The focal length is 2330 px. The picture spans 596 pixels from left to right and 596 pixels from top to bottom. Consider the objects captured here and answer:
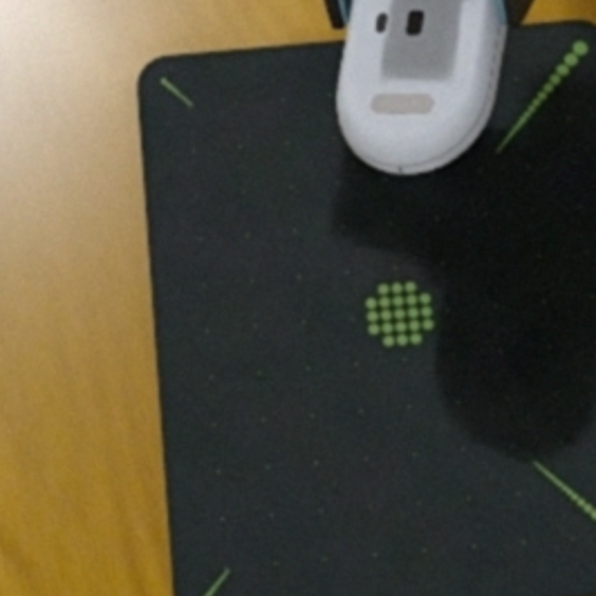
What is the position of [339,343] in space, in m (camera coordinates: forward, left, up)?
(0.963, -0.017, -0.019)

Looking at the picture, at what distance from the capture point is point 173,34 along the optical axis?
100.8cm

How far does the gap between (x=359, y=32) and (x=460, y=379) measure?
0.558ft

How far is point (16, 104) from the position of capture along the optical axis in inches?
39.36

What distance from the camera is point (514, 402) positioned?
954 millimetres

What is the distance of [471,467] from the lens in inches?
37.25

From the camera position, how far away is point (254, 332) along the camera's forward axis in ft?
3.17

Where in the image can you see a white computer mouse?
(413, 39)

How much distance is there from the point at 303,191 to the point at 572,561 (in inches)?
7.53

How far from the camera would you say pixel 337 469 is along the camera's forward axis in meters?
0.95

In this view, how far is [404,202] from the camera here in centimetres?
98.1

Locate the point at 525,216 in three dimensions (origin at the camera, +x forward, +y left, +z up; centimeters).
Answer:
(97.8, -9.5, 3.4)

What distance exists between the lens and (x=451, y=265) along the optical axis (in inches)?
38.27
